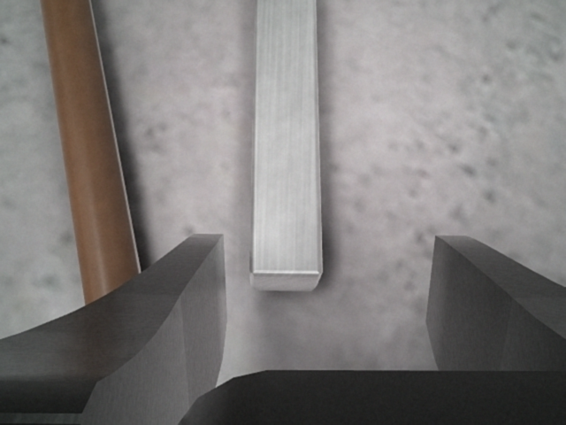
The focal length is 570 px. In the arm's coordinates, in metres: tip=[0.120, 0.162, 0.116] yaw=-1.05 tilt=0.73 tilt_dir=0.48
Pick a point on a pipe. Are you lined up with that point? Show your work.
Pipe: pixel (80, 156)
Going straight down, the gripper lands at: (311, 314)
Error right in the picture ≈ -0.062 m
Error up in the picture ≈ 0.039 m
Picture right, in the arm's axes = (cos(yaw), sin(yaw)) = (cos(-1.05), sin(-1.05)) = (0.498, -0.867)
Picture up, in the arm's axes = (-sin(yaw), cos(yaw)) = (0.867, 0.498)
Move = error right × picture right + error up × picture up = -0.062 × (0.498, -0.867) + 0.039 × (0.867, 0.498) = (0.003, 0.073) m
Goal = tip + move = (0.120, 0.162) + (0.003, 0.073) = (0.123, 0.235) m
Distance to move = √(0.003² + 0.073²) = 0.073 m
Lined up (within 0.02 m)? 0.073 ≥ 0.02, so no
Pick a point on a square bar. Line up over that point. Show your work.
Square bar: pixel (279, 195)
Going straight down, the gripper lands at: (311, 314)
Error right in the picture ≈ -0.009 m
Error up in the picture ≈ 0.027 m
Picture right, in the arm's axes = (cos(yaw), sin(yaw)) = (cos(-1.05), sin(-1.05)) = (0.498, -0.867)
Picture up, in the arm's axes = (-sin(yaw), cos(yaw)) = (0.867, 0.498)
Move = error right × picture right + error up × picture up = -0.009 × (0.498, -0.867) + 0.027 × (0.867, 0.498) = (0.019, 0.021) m
Goal = tip + move = (0.120, 0.162) + (0.019, 0.021) = (0.139, 0.183) m
Distance to move = √(0.019² + 0.021²) = 0.028 m
Lined up already (within 0.02 m)? 0.028 ≥ 0.02, so no
